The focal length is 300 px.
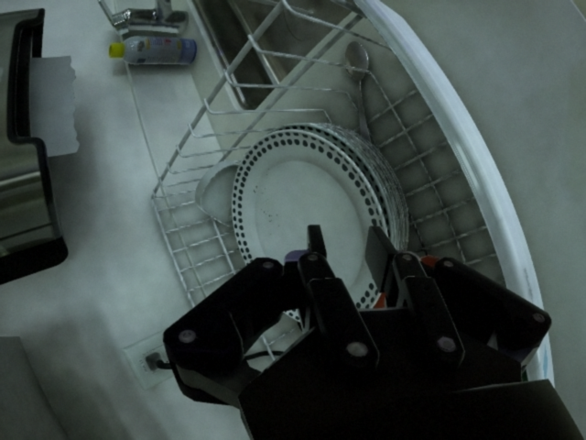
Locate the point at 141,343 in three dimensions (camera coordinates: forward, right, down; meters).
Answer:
(0.394, -0.233, 0.189)

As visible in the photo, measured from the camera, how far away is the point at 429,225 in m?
0.344

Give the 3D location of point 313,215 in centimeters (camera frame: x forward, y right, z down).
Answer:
(37.0, 2.5, -0.5)

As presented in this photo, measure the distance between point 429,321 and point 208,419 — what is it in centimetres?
48.5

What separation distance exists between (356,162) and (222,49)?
453 mm

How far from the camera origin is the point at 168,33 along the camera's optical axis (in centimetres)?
62.6

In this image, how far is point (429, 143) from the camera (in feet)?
1.043

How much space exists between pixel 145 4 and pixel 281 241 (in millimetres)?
760

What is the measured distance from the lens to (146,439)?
1.111 ft

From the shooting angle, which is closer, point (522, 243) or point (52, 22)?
point (522, 243)

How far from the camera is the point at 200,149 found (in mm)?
577

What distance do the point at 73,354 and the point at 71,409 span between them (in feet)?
0.283

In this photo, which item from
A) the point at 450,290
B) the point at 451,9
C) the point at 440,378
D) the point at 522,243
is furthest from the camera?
the point at 451,9

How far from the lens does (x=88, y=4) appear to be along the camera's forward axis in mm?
509

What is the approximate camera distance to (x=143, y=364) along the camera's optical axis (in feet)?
1.254

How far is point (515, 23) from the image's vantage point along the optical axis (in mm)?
203

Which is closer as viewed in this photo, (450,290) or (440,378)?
(440,378)
